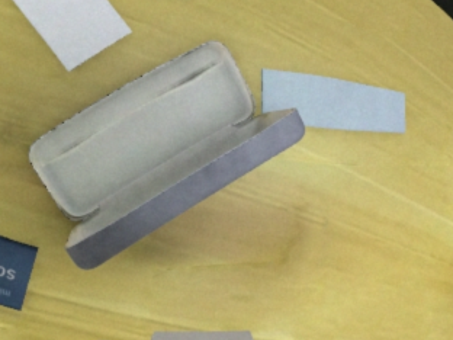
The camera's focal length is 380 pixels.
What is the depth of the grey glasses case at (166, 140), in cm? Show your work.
Physical size ≈ 16.1 cm
Edge pixels: (59, 207), (249, 89)
Apparent size = √((249 − 59)² + (207 − 89)²) = 224 px
Depth = focal length × physical size ÷ apparent size = 380 × 16.1 ÷ 224 = 27.3 cm
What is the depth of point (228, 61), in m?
0.256
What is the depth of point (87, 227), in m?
0.251
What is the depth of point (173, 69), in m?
0.257
